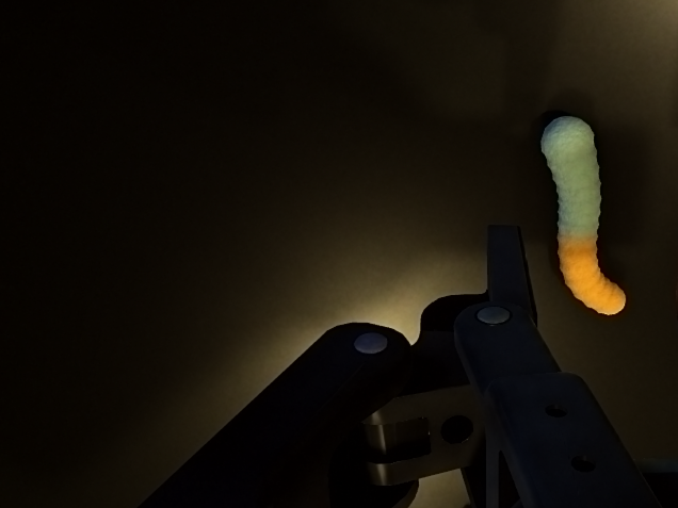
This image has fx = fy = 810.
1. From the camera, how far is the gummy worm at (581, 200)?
18.7 centimetres.
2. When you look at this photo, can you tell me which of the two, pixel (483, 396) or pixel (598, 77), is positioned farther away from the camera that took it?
Pixel (598, 77).
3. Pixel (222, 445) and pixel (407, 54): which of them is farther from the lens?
Pixel (407, 54).
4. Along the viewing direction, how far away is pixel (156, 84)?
20.0 centimetres.
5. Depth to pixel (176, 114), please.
20.3 centimetres.
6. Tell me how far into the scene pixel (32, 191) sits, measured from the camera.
21.7 centimetres.
